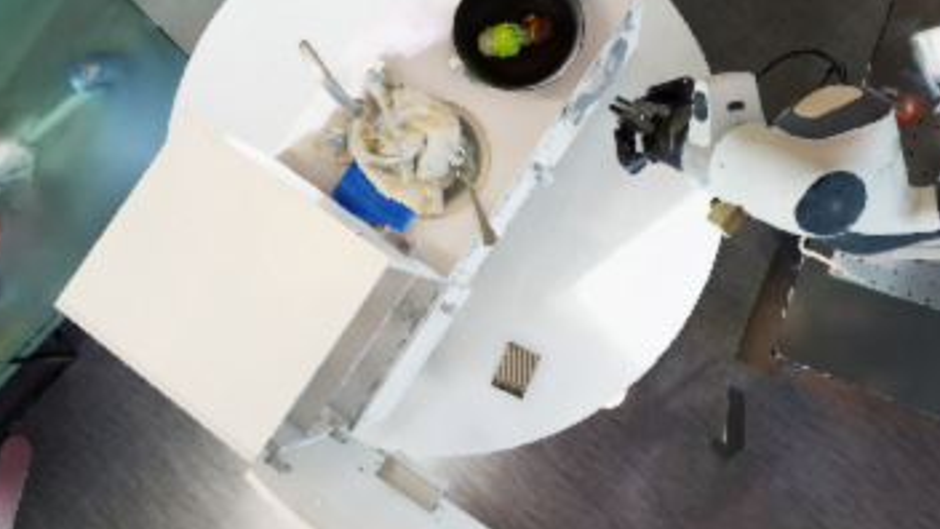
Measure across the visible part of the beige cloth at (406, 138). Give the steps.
Real size ≈ 15.2 cm
Opposite edges: (380, 191), (429, 93)
Apparent size = sqrt((429 - 380)^2 + (191 - 93)^2) = 110 px
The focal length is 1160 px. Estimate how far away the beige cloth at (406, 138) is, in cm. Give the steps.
Distance = focal length * real size / apparent size = 1160 * 15.2 / 110 = 160.3 cm
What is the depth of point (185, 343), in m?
1.226
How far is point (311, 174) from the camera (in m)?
1.621
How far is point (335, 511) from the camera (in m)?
1.214
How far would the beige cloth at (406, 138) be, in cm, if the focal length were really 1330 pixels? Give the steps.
Distance = focal length * real size / apparent size = 1330 * 15.2 / 110 = 183.8 cm
